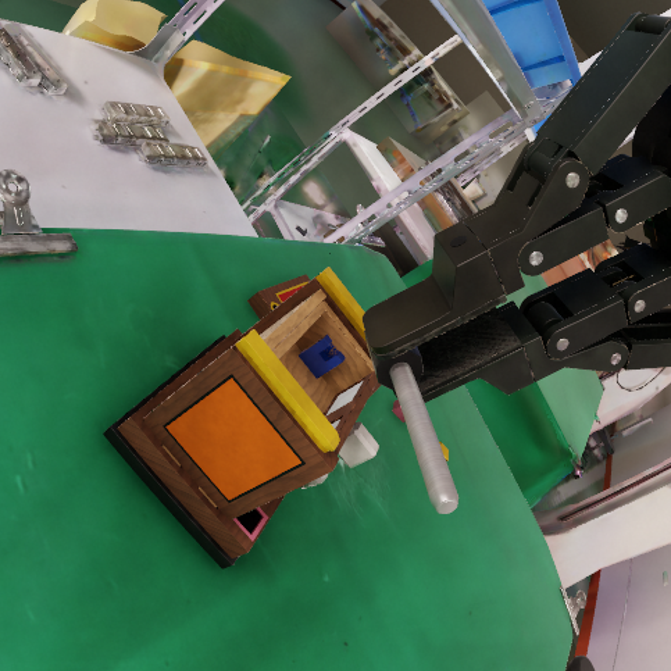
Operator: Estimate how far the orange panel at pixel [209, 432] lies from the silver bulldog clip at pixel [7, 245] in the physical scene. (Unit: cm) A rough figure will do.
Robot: Looks like 16 cm.
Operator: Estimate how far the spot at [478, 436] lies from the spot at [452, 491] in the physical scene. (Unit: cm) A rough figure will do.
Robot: Looks like 59 cm.
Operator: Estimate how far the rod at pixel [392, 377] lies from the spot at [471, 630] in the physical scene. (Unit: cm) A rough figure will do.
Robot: Looks like 40 cm.
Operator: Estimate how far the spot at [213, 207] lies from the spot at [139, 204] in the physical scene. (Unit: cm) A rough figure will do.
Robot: Looks like 13 cm.
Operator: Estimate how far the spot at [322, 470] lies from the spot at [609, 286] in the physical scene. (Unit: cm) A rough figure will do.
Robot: Looks like 14 cm.
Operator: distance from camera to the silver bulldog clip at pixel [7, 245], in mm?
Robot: It's 276 mm away.
